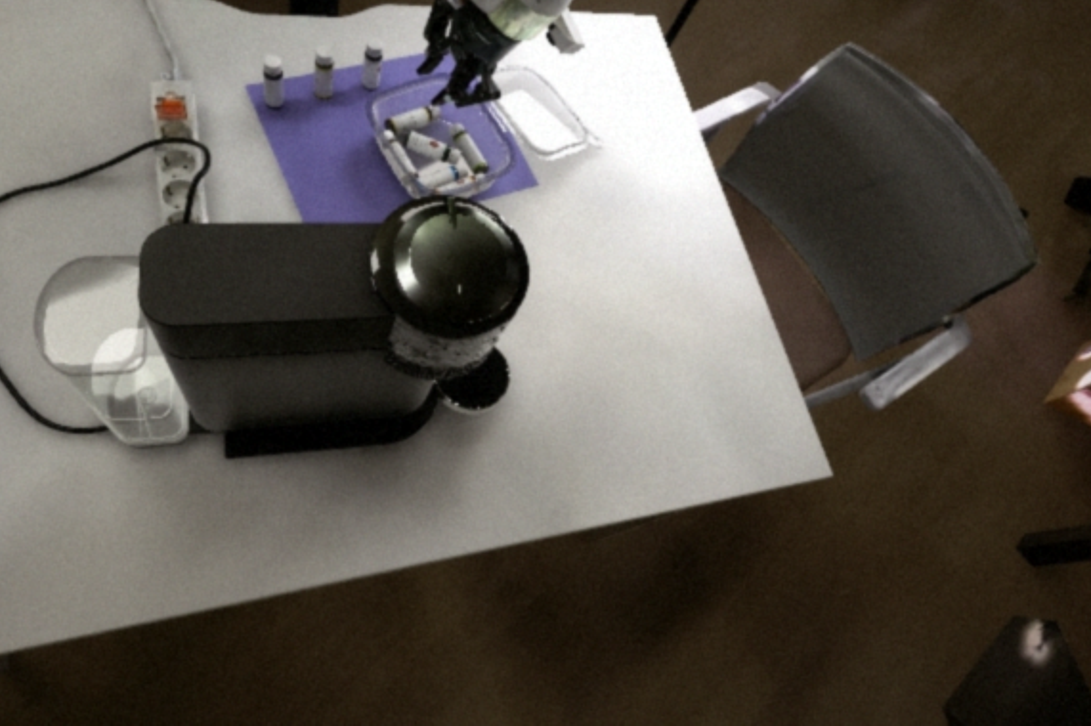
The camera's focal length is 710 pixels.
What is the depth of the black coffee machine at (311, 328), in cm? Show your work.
Physical size ≈ 26.9 cm
Edges: (157, 342), (517, 311)
Size in the image = √((517 - 157)² + (342 - 311)²) = 361 px
Depth = focal length · physical size / size in the image = 710 · 26.9 / 361 = 52.9 cm
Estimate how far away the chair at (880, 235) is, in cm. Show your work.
Physical size ≈ 54.3 cm
Edges: (808, 73), (939, 366)
Size in the image = √((939 - 808)² + (366 - 73)²) = 321 px
Depth = focal length · physical size / size in the image = 710 · 54.3 / 321 = 120.1 cm
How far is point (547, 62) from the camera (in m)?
1.106
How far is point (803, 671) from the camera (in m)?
1.563
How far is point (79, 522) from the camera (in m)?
0.686
